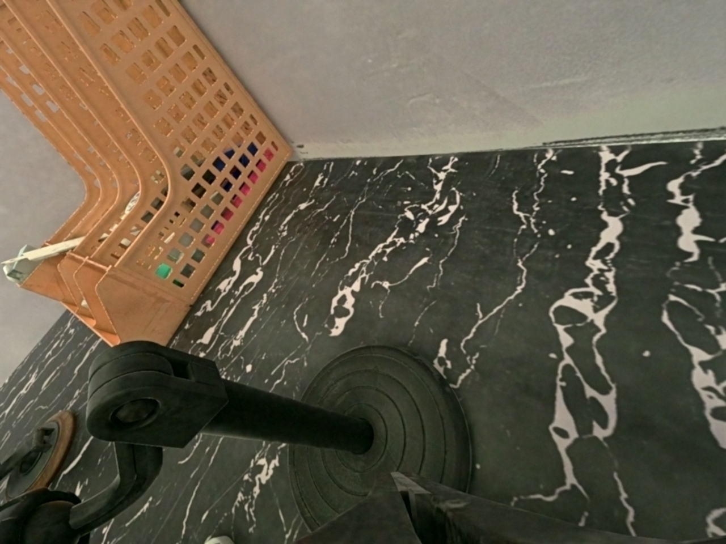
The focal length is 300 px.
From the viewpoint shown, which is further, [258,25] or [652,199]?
[258,25]

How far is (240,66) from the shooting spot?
1.124ft

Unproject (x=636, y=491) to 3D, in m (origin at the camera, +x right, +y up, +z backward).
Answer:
(0.115, -0.092, -0.125)

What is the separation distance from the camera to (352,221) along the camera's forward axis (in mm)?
298

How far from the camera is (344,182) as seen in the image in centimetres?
33.9

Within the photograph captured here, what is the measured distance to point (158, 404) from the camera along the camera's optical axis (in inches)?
2.93

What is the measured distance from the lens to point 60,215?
55.5cm

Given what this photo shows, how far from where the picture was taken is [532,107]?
0.25m

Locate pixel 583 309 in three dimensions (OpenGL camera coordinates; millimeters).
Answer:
(125, -21, -168)

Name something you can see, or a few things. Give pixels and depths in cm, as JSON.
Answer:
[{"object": "phone stand", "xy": [55, 432], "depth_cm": 32.7}, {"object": "black round base stand", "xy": [330, 455], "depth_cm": 17.0}, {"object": "orange organizer tray", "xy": [122, 285], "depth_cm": 29.4}]

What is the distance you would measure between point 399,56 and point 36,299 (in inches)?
29.28

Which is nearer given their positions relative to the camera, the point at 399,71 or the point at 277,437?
the point at 277,437

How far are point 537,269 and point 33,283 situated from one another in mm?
608

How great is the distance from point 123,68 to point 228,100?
101mm

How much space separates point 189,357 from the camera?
8.8 cm

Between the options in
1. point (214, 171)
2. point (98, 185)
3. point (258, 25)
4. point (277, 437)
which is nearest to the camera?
point (277, 437)

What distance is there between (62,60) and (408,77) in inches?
13.52

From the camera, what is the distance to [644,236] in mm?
173
